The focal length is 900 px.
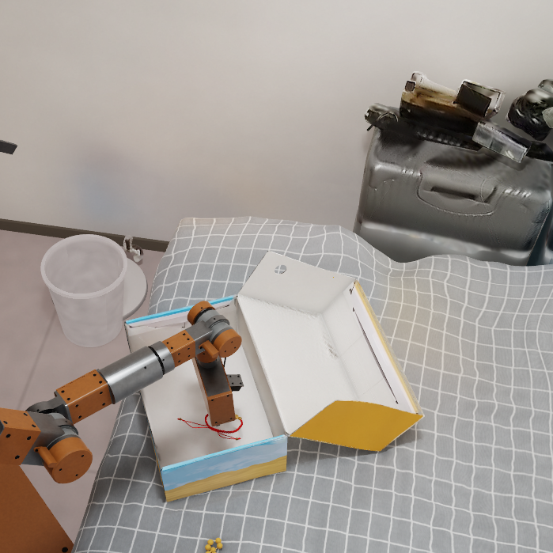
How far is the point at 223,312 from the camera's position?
1.825 m

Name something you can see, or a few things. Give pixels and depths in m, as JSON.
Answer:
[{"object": "white bin", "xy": [89, 266], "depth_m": 2.539}]

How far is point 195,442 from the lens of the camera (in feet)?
5.632

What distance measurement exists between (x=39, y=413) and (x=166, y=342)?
0.753ft

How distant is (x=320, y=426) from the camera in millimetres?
1590

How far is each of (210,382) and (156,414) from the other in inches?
10.68

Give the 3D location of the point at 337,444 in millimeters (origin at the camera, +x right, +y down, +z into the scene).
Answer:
(113, 310, 1662)

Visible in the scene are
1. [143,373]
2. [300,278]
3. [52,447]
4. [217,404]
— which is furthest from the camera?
[300,278]

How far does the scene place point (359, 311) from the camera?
1.855 meters

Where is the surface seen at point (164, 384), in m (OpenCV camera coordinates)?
(-0.225, 0.217, 1.807)

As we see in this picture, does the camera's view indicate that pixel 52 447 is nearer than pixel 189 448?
Yes

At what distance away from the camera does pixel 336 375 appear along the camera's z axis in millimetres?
1818

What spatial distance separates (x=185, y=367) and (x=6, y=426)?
0.676 meters

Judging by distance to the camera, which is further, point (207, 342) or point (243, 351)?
point (243, 351)

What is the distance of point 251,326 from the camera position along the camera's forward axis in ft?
5.762

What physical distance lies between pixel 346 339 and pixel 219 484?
417 mm

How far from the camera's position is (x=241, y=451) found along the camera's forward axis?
5.188 feet

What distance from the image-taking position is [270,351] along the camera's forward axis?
1738mm
